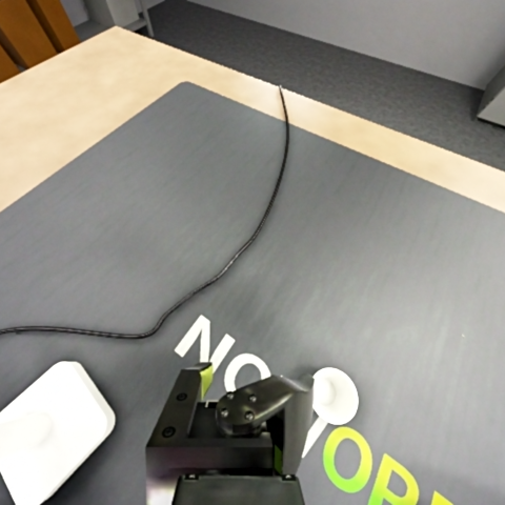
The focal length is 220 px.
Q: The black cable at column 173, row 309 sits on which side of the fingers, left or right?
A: left
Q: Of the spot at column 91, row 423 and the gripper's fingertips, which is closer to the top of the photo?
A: The gripper's fingertips.
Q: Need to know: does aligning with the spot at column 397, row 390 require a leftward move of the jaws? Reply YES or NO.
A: NO.
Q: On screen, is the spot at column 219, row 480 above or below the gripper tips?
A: Below.
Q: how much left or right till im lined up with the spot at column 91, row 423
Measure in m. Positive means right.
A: -0.114
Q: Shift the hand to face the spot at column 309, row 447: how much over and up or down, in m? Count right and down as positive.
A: 0.058, 0.089
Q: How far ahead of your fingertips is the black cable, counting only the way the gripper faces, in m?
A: 0.086
